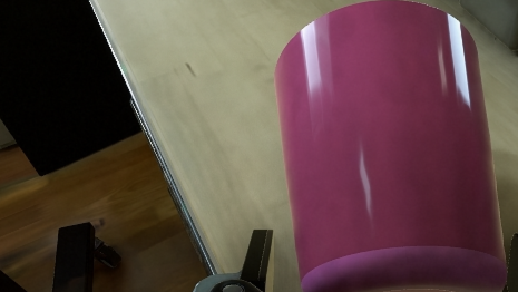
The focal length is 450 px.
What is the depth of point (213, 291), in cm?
10.7
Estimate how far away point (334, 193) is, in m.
0.119
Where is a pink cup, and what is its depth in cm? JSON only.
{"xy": [353, 116], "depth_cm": 12.5}
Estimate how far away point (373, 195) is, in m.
0.113
